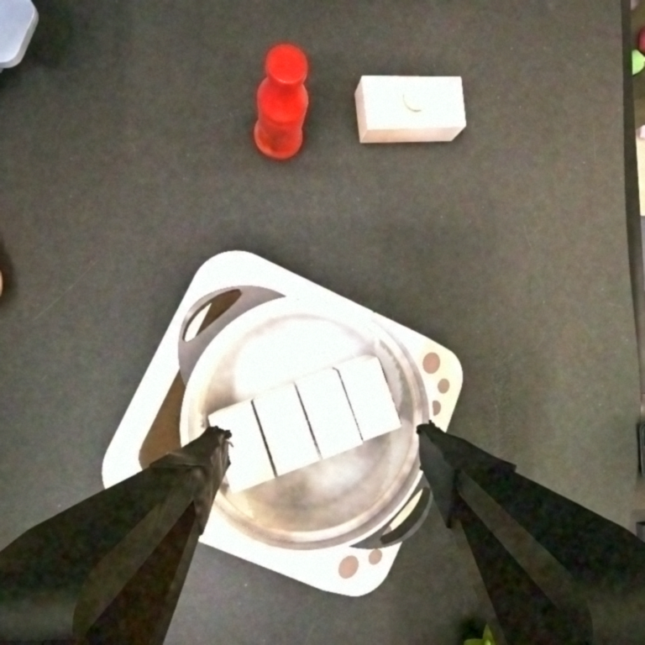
**Question:** Point (642, 127) or point (384, 38), which one's closer?
**Answer:** point (384, 38)

**Question:** Depth to the white rectangular block located at (411, 114), please.
**Answer:** about 28.9cm

**Question:** Pick the nearer of point (284, 415) and point (3, 85).
**Answer:** point (284, 415)

